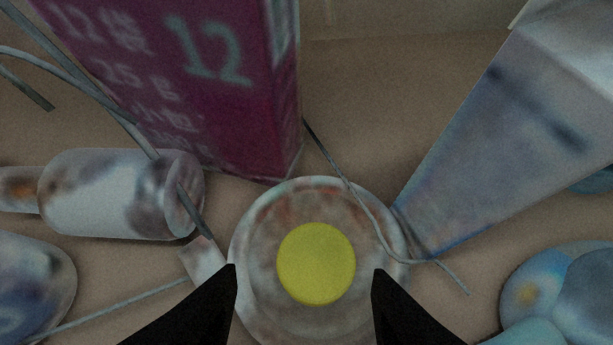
The gripper, to aim squarely at the spot at 109,73, must move in the image up.
Measured left/right from the fingertips, the spot at 73,17 sits 8.9 centimeters left.
To line the gripper up with the spot at 73,17 in its own frame, it must move 9.2 centimeters up.
